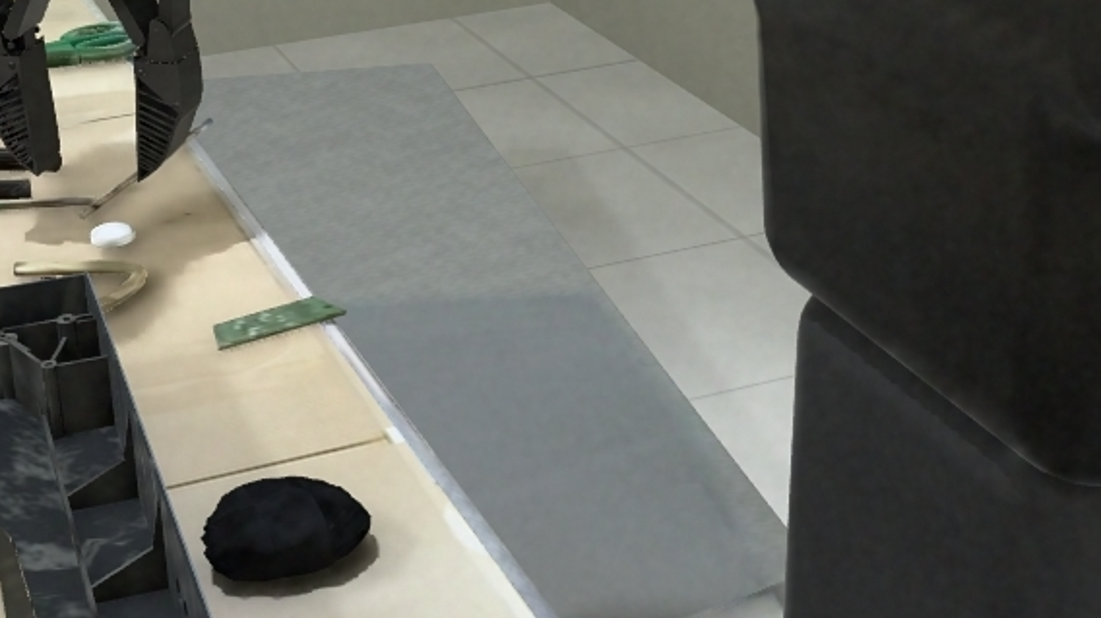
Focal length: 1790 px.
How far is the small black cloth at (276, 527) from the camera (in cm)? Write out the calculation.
Actual size ≈ 5.9 cm
Edge pixels: (201, 540), (367, 512)
Size in pixels = √((367 − 201)² + (540 − 512)²) = 168 px
Distance from the camera = focal length × actual size ÷ size in pixels = 1790 × 5.9 ÷ 168 = 62.9 cm
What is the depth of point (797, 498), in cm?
82.3
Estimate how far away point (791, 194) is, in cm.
76.6
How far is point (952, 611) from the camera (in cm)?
71.7
